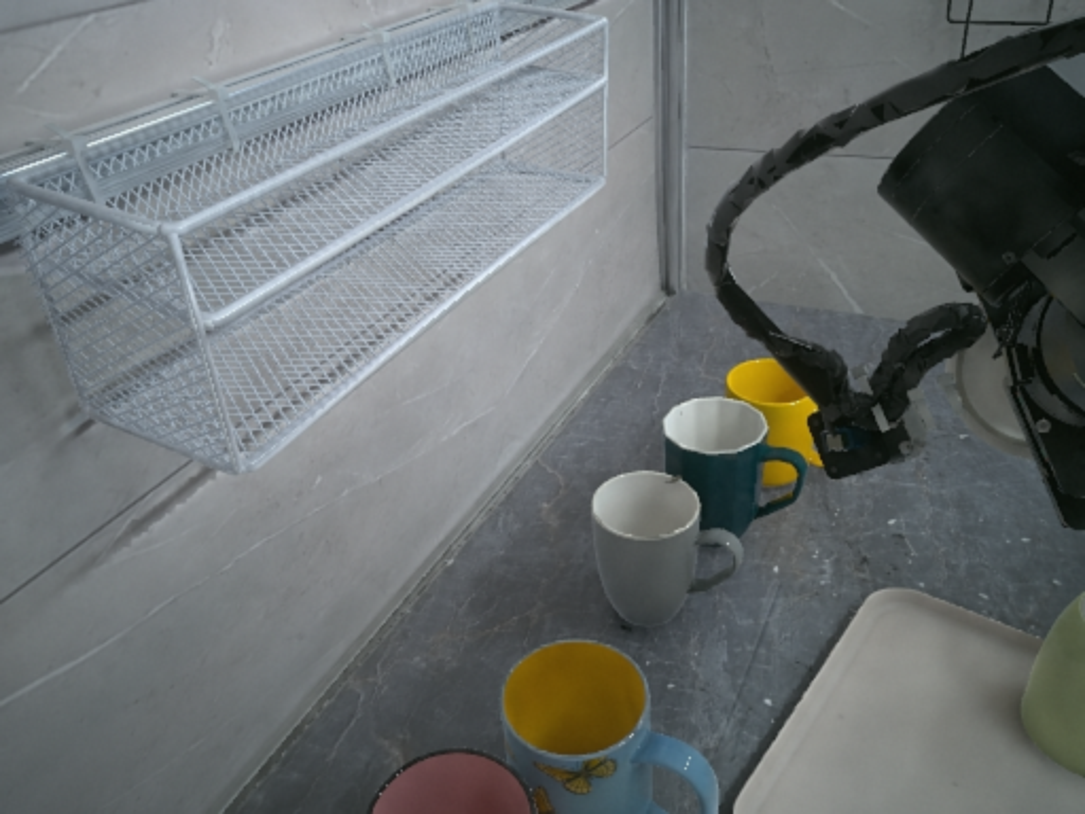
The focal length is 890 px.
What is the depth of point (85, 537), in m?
0.495
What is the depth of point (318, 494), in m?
0.669
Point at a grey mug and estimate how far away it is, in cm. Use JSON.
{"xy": [649, 560], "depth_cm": 64.5}
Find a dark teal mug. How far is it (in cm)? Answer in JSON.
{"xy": [730, 494], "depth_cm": 72.0}
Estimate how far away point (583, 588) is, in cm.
74.3
